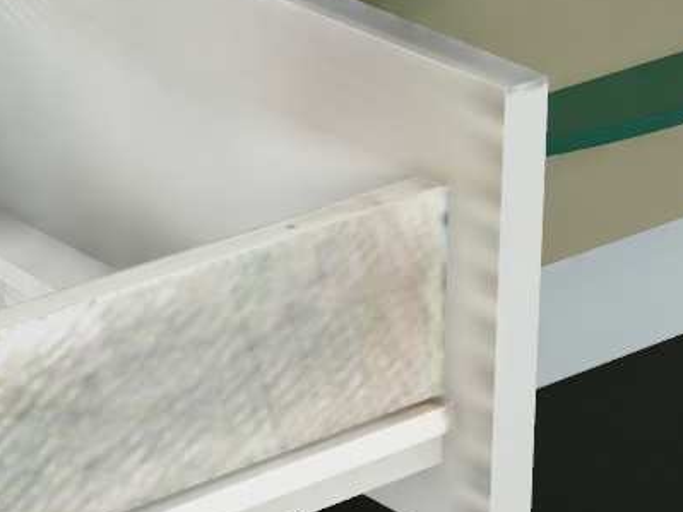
[INFO] camera depth of point 17,180 (cm): 122.7
[INFO] point 43,362 depth (from camera) (cm): 95.4
[INFO] est. distance point 77,11 to point 43,362 (cm): 24.5
[INFO] point 231,192 distance from lens (cm): 112.9
[INFO] nearer item, point 293,488 vs point 577,422: point 293,488
[INFO] point 269,264 distance to camera (cm): 100.1
